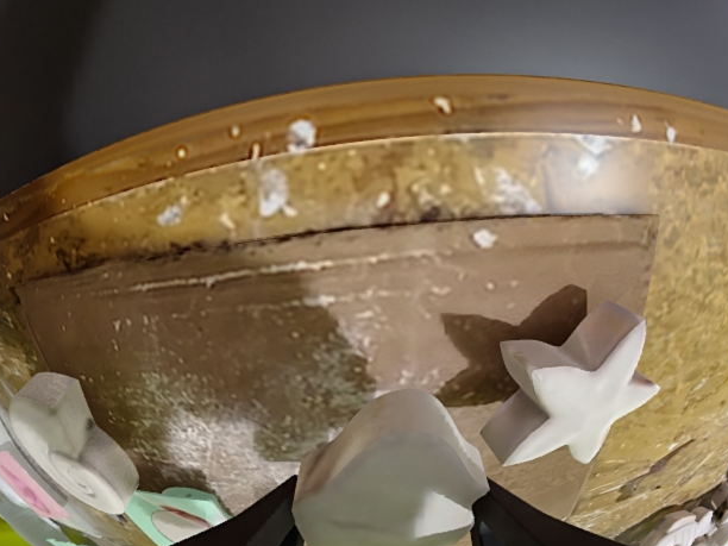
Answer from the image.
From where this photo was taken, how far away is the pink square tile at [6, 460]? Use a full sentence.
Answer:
In camera coordinates, the pink square tile at [6, 460] has a depth of 7 inches.
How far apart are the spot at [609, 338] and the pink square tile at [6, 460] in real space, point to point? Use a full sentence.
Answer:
The Euclidean distance from the spot at [609, 338] to the pink square tile at [6, 460] measures 16 inches.
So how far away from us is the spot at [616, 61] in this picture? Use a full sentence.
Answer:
The range from the camera to the spot at [616, 61] is 6 inches.
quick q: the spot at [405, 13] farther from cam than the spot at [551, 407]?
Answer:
Yes.
